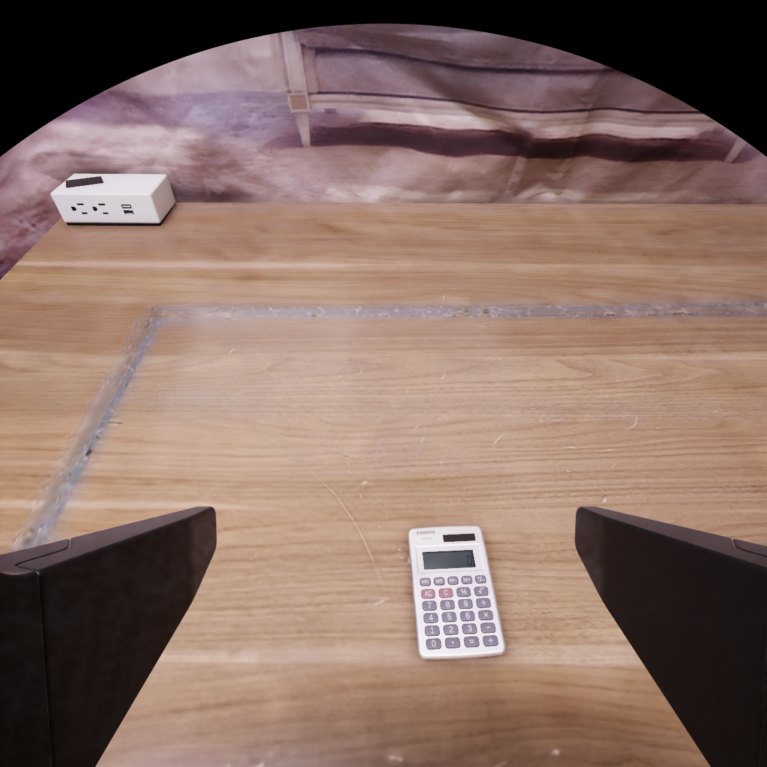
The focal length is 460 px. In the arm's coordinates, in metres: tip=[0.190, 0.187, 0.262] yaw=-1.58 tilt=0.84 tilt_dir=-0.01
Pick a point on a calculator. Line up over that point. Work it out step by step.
Calculator: at (467, 612)
Spot straight below the gripper: (387, 701)
Gap right in the picture ≈ 0.055 m
Gap up in the picture ≈ 0.049 m
Picture right, in the arm's axes = (cos(yaw), sin(yaw)) = (cos(-1.58), sin(-1.58)) = (-0.009, -1.000)
Picture up, in the arm's axes = (-sin(yaw), cos(yaw)) = (1.000, -0.009)
Move = gap right × picture right + gap up × picture up = 0.055 × (-0.009, -1.000) + 0.049 × (1.000, -0.009) = (0.049, -0.055) m
Goal = tip + move = (0.190, 0.187) + (0.049, -0.055) = (0.239, 0.132) m
Distance to move = √(0.049² + (-0.055)²) = 0.074 m
Lined up before moving (within 0.02 m)? 0.074 ≥ 0.02, so no
